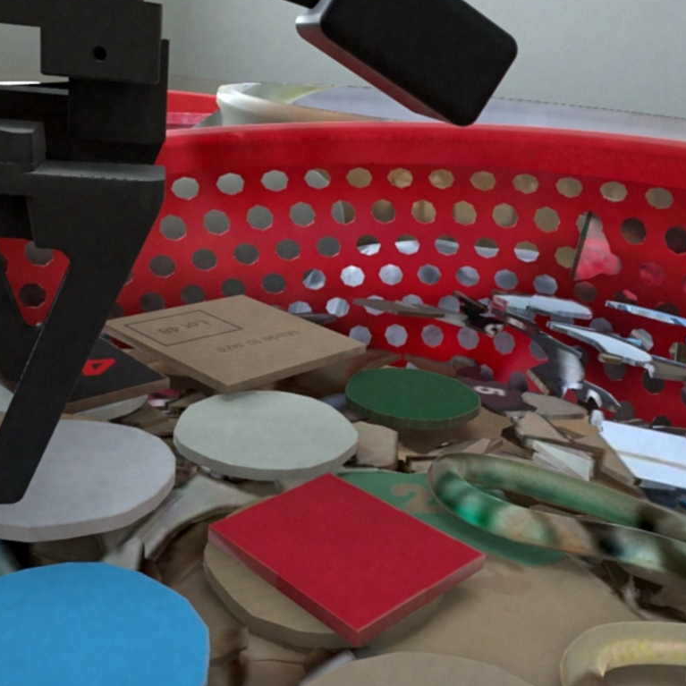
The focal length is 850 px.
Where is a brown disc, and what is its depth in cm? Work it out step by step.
Position in the image: (261, 614)
Edge pixels: (253, 631), (281, 593)
Apparent size = sqrt((281 - 253)^2 + (631 - 593)^2) = 47 px
Real size ≈ 1.0 cm
Distance from the camera = focal length * real size / apparent size = 850 * 1.0 / 47 = 18.1 cm
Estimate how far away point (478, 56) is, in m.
0.184
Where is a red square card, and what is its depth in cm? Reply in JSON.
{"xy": [381, 579], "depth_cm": 18.3}
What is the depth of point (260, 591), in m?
0.182
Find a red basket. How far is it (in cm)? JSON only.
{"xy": [673, 159], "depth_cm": 34.1}
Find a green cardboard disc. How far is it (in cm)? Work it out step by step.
Position in the image: (391, 388)
Edge pixels: (345, 390), (480, 407)
Apparent size = sqrt((480 - 345)^2 + (407 - 390)^2) = 136 px
Real size ≈ 4.9 cm
Distance from the camera = focal length * real size / apparent size = 850 * 4.9 / 136 = 30.6 cm
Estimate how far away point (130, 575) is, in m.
0.169
